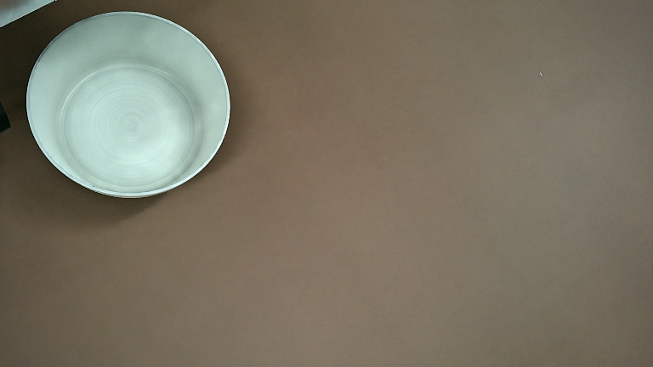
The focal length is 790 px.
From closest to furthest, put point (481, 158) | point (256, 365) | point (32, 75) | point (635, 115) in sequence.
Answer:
point (32, 75), point (256, 365), point (481, 158), point (635, 115)

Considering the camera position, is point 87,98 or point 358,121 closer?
point 87,98

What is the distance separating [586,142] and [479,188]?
10.1cm

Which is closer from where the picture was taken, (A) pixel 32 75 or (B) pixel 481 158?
(A) pixel 32 75

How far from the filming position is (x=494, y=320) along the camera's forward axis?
1.787 ft

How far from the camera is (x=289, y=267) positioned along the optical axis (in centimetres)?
52.0

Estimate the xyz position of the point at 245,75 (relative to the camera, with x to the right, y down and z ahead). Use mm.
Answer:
(-57, -76, 550)

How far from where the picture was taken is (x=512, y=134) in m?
0.589

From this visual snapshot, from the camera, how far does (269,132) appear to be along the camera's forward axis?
1.781ft

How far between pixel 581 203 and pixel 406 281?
15.3cm

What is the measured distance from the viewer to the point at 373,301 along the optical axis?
0.528 metres

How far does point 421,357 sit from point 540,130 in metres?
0.198

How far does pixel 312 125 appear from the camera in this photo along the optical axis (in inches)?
21.74

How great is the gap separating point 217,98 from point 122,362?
174mm

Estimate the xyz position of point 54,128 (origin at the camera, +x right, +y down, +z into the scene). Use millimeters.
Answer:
(-172, -35, 500)

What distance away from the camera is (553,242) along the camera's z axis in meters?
0.573

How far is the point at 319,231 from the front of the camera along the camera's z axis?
1.745ft
